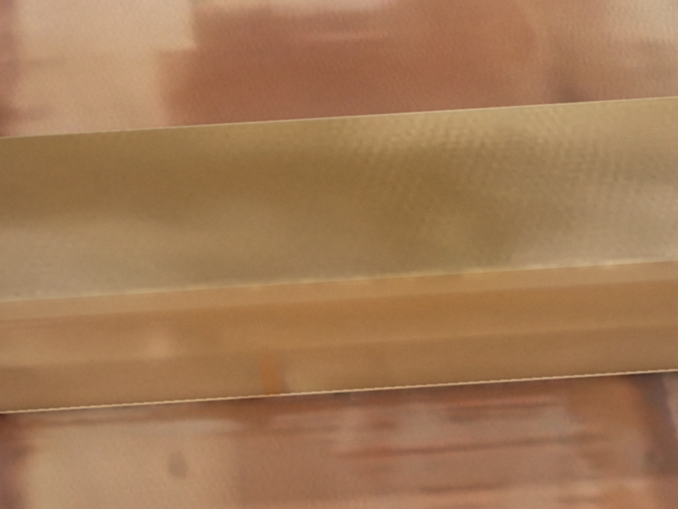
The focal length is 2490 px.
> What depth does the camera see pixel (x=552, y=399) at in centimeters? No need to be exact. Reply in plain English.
72 centimeters or so.
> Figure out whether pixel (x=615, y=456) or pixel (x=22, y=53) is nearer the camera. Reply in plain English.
Pixel (x=615, y=456) is closer to the camera.
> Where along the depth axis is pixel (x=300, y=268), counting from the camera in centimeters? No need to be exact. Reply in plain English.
Somewhere near 68 centimeters.
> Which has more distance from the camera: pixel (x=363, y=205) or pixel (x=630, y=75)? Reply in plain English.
Pixel (x=630, y=75) is deeper.
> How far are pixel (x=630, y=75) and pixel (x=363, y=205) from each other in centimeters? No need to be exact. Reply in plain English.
Around 15 centimeters.
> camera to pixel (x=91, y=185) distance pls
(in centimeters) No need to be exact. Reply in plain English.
Somewhere near 70 centimeters.
